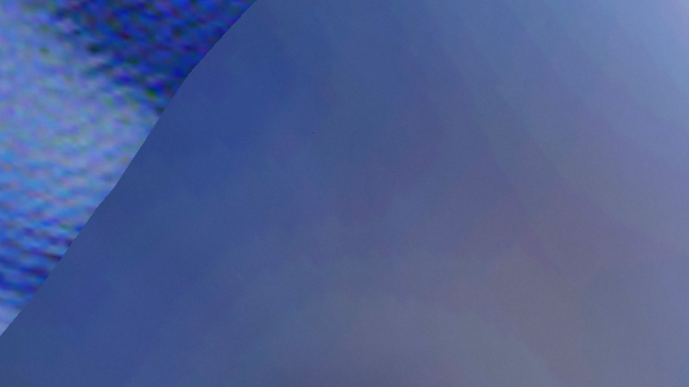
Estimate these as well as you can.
<question>Can you tell me which is farther away, the surface at (35, 165) or the surface at (334, 286)?</question>
<answer>The surface at (35, 165).</answer>
<question>Checking: how far is the surface at (115, 250) from my camera right now? Give it in centimeters.</question>
<answer>21.2cm.</answer>
<question>Estimate the distance from the camera to the surface at (604, 137). Give it in centimeters.</question>
<answer>20.8cm.</answer>
<question>What depth does the camera see the surface at (364, 355) at? Give it in centimeters.</question>
<answer>20.8cm.</answer>
<question>Range to the surface at (111, 9)? Give it in centimeters.</question>
<answer>23.8cm.</answer>
<question>Let me check the distance from the surface at (115, 250) to the surface at (447, 28). Give it in centimeters.</question>
<answer>9.1cm.</answer>
<question>Work out how far the surface at (447, 28) is from the camera's viewpoint. Give it in centimeters.</question>
<answer>20.7cm.</answer>
